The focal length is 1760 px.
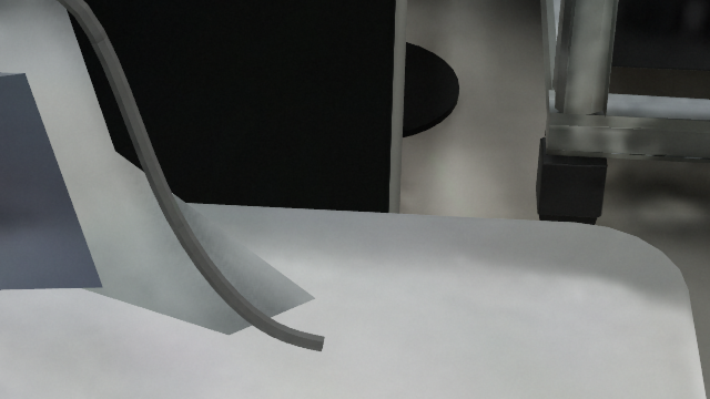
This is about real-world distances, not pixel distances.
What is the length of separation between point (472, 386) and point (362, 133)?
2.654ft

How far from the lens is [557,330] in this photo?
17.40 inches

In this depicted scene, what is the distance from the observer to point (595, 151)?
1.836 m

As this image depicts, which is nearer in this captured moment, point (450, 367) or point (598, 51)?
point (450, 367)

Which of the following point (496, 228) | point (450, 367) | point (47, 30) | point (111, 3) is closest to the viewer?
point (47, 30)

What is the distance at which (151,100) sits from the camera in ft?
4.012

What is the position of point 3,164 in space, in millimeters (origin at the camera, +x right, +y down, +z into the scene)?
(-68, -7, 342)

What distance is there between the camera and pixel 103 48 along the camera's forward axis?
345 mm

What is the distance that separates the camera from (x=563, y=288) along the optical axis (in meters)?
0.456

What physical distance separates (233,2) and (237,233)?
0.717 m

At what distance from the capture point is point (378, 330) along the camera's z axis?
0.440 meters

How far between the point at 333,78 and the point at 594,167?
2.287 feet

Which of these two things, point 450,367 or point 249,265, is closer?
point 249,265

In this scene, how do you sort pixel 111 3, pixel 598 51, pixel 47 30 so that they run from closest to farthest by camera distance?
pixel 47 30 < pixel 111 3 < pixel 598 51

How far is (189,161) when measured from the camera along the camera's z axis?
4.100ft

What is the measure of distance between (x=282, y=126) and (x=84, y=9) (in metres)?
0.887

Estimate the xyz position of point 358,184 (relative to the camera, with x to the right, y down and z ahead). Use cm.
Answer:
(0.3, -1.1, 125.2)

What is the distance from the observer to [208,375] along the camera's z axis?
42.5cm

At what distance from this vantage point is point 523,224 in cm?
47.9

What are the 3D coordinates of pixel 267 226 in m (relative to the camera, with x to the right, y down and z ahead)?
(-0.024, 0.007, 0.476)

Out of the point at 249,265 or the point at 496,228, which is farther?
the point at 496,228

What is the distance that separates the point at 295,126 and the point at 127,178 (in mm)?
858
